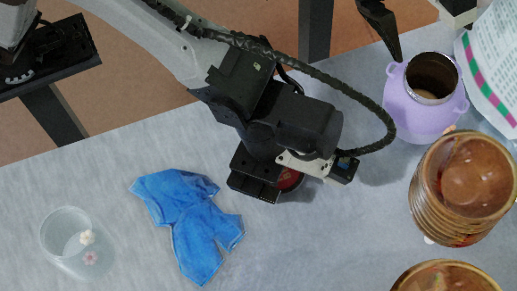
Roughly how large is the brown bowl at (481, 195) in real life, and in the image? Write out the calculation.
True size ≈ 11.5 cm
Edge pixels: (434, 142), (505, 213)
Size in the image = sqrt((505 - 434)^2 + (213 - 142)^2) = 100 px
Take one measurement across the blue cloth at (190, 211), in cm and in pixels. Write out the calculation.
True size ≈ 14.4 cm
Edge pixels: (164, 170), (223, 261)
Size in the image = sqrt((223 - 164)^2 + (261 - 170)^2) = 108 px
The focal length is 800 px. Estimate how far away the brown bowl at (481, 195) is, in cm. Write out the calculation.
Distance from the camera = focal length * true size / size in the image = 800 * 11.5 / 100 = 92.0 cm
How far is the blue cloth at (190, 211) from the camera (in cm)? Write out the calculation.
Distance from the camera = focal length * true size / size in the image = 800 * 14.4 / 108 = 106.7 cm
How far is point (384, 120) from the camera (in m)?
0.807
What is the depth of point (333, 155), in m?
0.946
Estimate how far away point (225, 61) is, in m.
0.797
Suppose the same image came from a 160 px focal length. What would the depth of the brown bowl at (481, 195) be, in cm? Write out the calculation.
Distance from the camera = focal length * true size / size in the image = 160 * 11.5 / 100 = 18.4 cm
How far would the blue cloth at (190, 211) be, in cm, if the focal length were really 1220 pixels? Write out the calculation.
Distance from the camera = focal length * true size / size in the image = 1220 * 14.4 / 108 = 162.7 cm
